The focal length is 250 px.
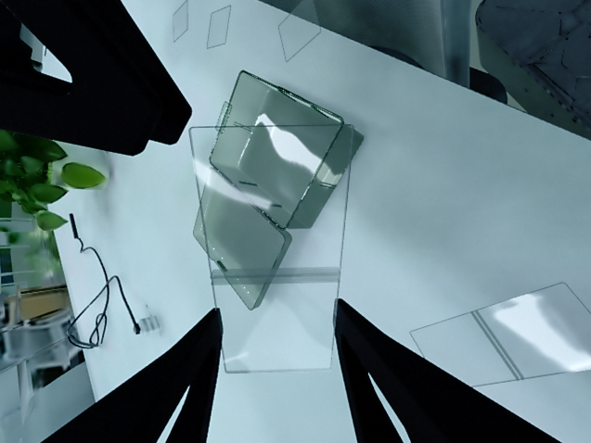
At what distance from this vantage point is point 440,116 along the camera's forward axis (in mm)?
221

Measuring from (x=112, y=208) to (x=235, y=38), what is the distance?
588 mm

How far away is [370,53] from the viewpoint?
0.258 m

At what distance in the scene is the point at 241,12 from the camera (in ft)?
1.220

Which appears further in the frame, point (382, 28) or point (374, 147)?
point (382, 28)

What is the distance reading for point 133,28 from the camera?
75 mm

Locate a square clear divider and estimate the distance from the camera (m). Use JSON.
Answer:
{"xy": [182, 25], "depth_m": 0.466}

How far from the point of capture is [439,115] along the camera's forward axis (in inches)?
8.70

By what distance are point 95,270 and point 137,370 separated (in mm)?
412

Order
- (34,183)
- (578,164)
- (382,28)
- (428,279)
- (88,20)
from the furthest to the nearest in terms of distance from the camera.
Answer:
(34,183), (382,28), (428,279), (578,164), (88,20)

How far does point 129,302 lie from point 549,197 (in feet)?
2.569

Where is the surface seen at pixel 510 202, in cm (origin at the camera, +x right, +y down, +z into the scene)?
(15.2, -1.2, 19.2)

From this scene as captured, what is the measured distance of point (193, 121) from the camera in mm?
445

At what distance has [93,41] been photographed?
1.87 inches

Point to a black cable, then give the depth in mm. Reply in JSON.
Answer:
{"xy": [136, 333], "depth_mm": 486}

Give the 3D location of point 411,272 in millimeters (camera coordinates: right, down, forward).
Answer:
(101, 46, 228)

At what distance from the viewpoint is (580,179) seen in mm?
173

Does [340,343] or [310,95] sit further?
[310,95]

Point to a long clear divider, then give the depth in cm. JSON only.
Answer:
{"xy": [282, 249], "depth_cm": 9.3}

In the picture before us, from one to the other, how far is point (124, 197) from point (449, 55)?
713 millimetres
